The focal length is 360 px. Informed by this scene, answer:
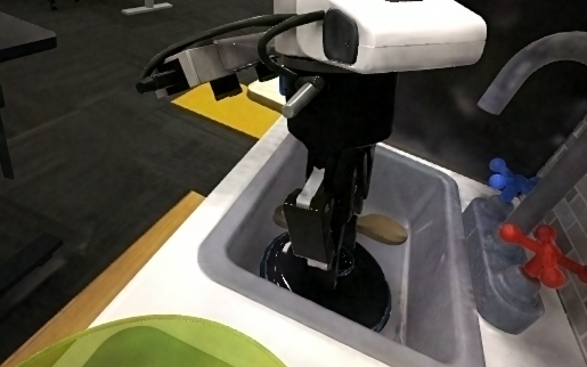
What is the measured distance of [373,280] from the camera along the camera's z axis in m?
0.32

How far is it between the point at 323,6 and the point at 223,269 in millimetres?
156

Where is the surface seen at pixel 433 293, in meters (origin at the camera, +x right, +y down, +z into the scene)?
(0.110, 0.087, 0.289)

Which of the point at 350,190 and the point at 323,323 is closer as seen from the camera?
the point at 323,323

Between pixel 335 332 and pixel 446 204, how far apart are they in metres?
0.20

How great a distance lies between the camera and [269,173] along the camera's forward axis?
307 mm

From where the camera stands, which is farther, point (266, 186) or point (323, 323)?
point (266, 186)

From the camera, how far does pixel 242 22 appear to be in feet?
0.65

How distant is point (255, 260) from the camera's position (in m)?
0.33

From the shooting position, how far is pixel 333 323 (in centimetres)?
21.2

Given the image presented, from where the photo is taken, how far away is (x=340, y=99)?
211mm

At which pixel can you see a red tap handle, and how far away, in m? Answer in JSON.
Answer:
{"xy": [543, 252], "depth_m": 0.229}

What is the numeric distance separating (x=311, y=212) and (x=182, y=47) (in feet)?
0.40

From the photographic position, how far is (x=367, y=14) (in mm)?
154

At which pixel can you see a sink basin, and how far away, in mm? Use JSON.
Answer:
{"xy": [447, 361], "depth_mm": 228}

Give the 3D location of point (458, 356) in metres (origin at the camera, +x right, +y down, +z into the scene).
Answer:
(0.099, 0.103, 0.221)

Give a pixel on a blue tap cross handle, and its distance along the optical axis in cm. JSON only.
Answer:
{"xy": [508, 192], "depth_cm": 30.6}

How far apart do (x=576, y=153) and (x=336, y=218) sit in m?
0.16

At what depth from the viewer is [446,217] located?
1.104 ft

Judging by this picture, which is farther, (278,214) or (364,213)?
(364,213)

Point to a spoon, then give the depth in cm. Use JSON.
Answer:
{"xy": [374, 229], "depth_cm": 39.3}
